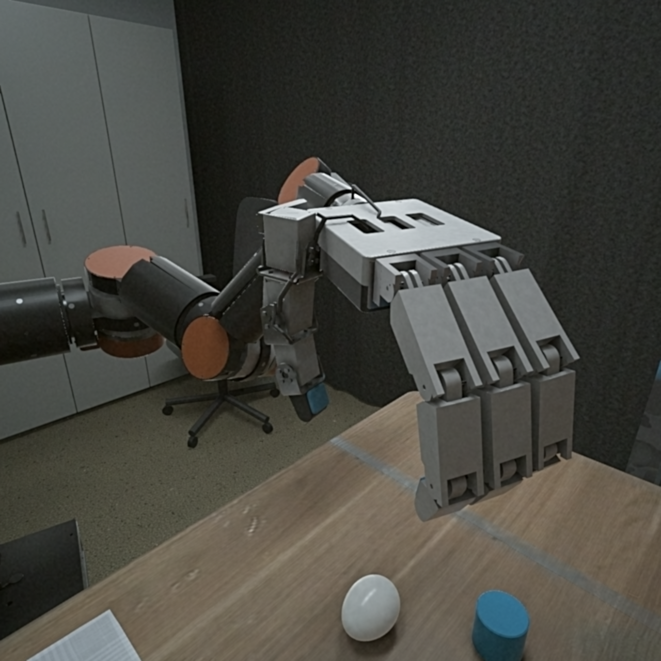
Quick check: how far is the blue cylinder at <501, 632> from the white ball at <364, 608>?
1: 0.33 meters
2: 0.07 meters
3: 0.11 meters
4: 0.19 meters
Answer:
3
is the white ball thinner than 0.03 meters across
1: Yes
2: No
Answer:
2
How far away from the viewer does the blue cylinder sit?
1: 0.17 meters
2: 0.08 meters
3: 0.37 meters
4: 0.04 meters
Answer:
3
